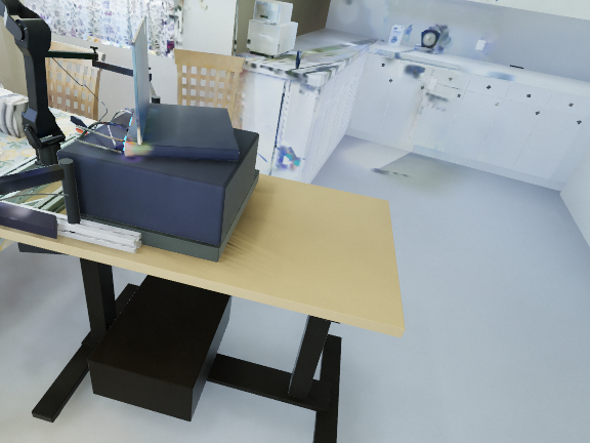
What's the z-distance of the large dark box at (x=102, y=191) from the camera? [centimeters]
It's 90.4 cm away.

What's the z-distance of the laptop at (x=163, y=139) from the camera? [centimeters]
It's 93.3 cm away.

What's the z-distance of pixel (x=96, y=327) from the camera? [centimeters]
It's 144.4 cm away.

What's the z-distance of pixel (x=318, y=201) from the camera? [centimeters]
It's 131.1 cm away.

